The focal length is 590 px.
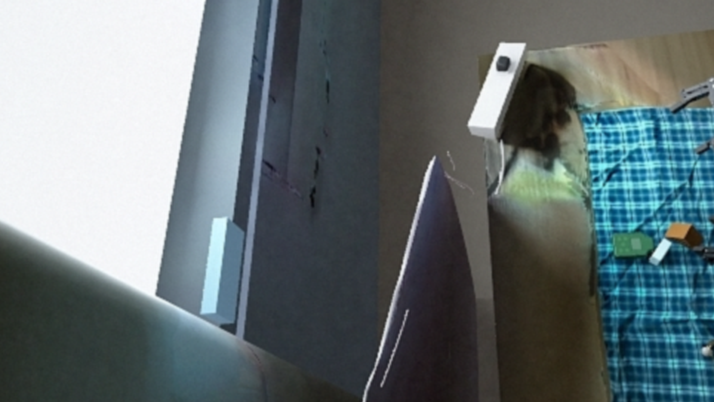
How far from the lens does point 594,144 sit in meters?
1.02

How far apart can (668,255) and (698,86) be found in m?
0.27

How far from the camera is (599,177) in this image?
992mm

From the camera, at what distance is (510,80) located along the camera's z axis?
1.07 m

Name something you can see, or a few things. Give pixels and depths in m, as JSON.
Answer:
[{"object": "long white box", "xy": [505, 60], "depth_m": 1.078}, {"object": "green case", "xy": [631, 241], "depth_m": 0.915}]

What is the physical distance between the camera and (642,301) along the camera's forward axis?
88.4cm

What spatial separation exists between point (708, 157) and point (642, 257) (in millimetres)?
226

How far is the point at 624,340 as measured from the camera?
868 mm

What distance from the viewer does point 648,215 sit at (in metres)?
0.94

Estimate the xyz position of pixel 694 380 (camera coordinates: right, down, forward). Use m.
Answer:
(0.510, 0.267, 0.819)

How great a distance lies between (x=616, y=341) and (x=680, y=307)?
0.378 ft

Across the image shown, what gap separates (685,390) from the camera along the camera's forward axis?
2.681 ft

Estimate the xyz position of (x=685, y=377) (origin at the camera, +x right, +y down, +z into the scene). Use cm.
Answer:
(49.9, 26.4, 82.4)

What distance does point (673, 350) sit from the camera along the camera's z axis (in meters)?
0.84
